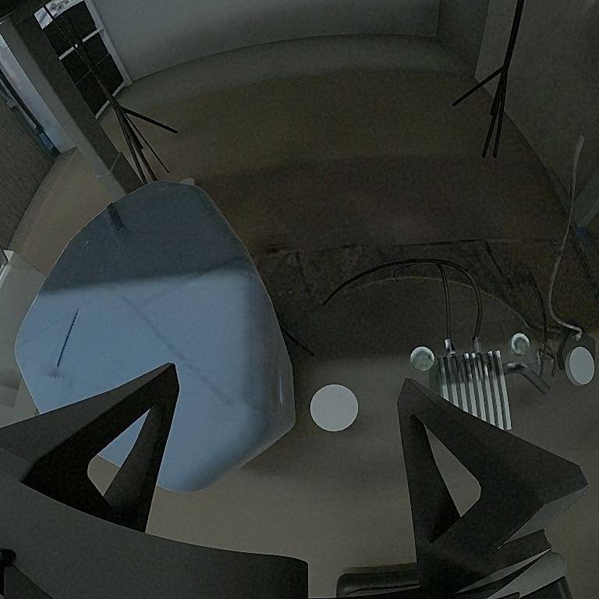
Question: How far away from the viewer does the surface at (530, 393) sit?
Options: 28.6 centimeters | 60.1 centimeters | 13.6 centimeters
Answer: 60.1 centimeters

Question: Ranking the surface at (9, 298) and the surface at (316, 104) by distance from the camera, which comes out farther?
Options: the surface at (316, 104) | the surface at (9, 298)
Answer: the surface at (316, 104)

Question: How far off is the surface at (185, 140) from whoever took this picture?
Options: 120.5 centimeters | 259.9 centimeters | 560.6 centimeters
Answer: 120.5 centimeters

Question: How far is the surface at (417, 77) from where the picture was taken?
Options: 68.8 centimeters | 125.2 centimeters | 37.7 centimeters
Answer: 125.2 centimeters

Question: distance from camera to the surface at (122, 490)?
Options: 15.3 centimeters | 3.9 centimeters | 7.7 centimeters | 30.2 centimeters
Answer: 7.7 centimeters

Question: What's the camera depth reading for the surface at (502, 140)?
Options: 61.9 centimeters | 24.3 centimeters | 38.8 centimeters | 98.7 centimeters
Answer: 98.7 centimeters

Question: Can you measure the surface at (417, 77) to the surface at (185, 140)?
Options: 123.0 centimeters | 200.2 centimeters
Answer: 123.0 centimeters

